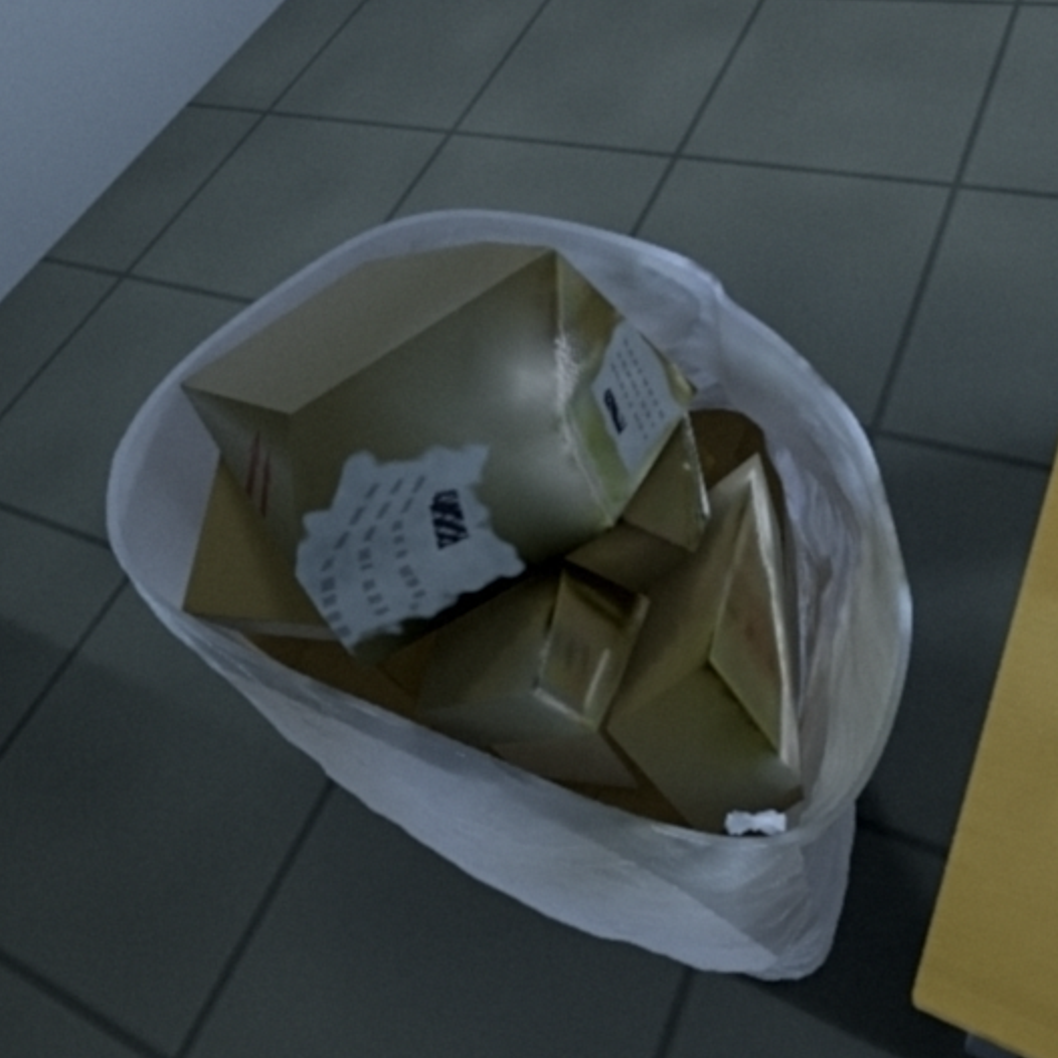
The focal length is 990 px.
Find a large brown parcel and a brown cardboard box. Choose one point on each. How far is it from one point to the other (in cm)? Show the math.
Large brown parcel: at (473, 407), depth ~ 62.5 cm
Brown cardboard box: at (715, 662), depth ~ 61.5 cm
Offset in the image plane ~ 22.0 cm
Depth offset = 62.5 - 61.5 = 1.0 cm
Total distance = sqrt(offset in the image plane**2 + depth offset**2) = sqrt(22.0**2 + 1.0**2) = 22.0 cm
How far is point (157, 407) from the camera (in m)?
0.856
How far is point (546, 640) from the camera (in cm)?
62.5
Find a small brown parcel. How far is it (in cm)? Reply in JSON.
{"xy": [489, 670], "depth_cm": 65.4}
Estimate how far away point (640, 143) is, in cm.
222.1
